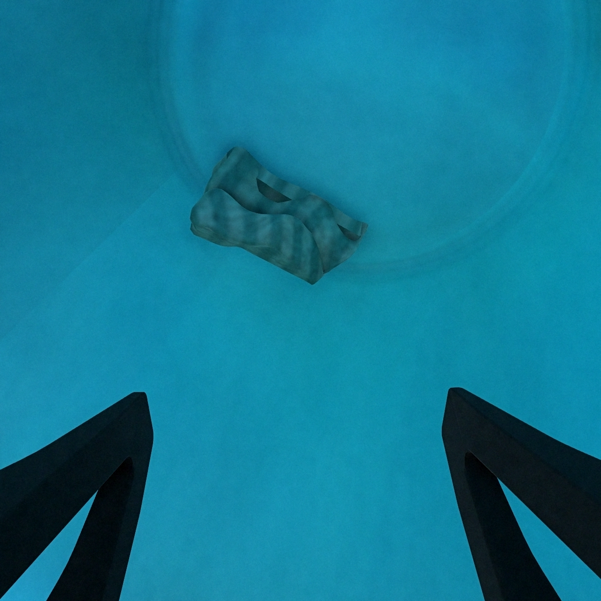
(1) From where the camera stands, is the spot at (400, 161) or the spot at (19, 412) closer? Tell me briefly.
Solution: Looks like the spot at (19, 412).
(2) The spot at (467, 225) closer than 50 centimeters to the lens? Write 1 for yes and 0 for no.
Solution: 1
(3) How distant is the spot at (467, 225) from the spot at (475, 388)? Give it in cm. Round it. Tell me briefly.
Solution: Roughly 11 centimeters in a straight line.
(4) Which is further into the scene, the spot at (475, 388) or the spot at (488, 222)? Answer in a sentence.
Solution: The spot at (488, 222) is deeper.
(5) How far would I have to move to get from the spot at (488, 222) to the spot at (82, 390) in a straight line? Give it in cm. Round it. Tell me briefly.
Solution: Around 25 centimeters.
